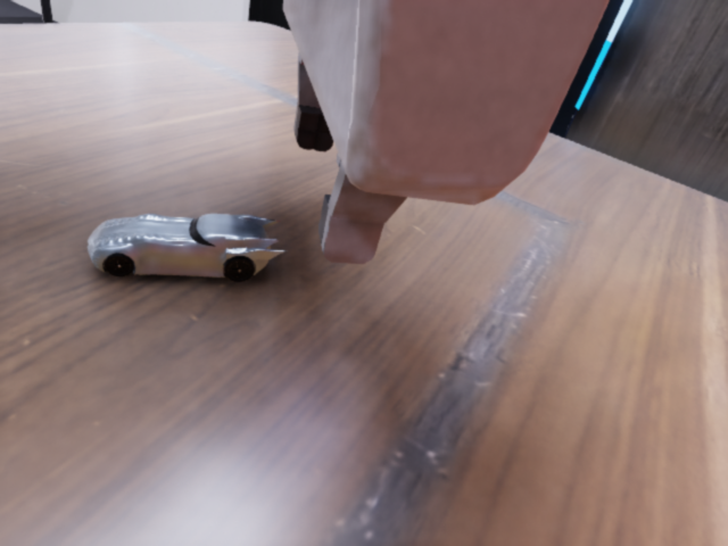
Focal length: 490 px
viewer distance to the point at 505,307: 239 mm.
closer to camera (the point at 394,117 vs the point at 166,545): The point at 394,117.
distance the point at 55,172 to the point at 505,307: 233 mm.
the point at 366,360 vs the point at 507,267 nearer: The point at 366,360.
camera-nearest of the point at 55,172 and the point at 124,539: The point at 124,539.
